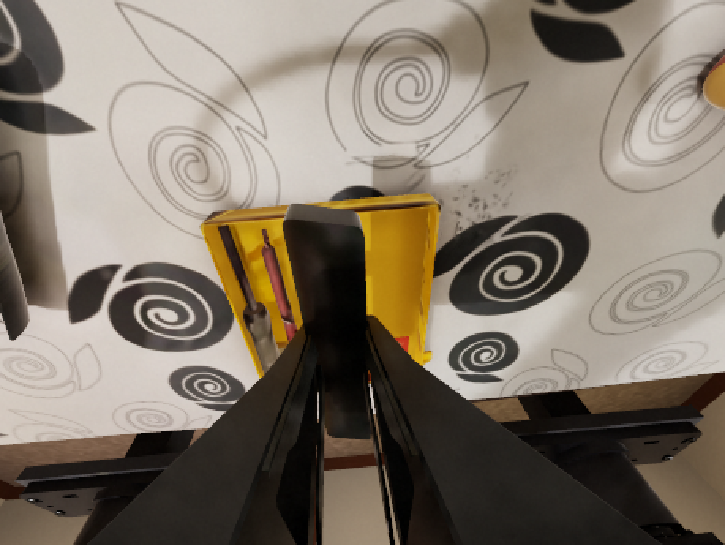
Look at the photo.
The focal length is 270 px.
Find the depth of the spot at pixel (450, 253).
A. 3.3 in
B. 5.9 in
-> B.
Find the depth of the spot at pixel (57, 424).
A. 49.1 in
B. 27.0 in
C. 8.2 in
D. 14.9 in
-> C.
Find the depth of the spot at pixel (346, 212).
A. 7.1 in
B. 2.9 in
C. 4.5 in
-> B.
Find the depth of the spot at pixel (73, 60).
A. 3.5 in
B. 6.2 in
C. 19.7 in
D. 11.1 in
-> A.
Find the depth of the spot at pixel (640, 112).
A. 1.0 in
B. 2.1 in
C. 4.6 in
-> C.
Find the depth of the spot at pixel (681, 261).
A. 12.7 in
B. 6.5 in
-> B.
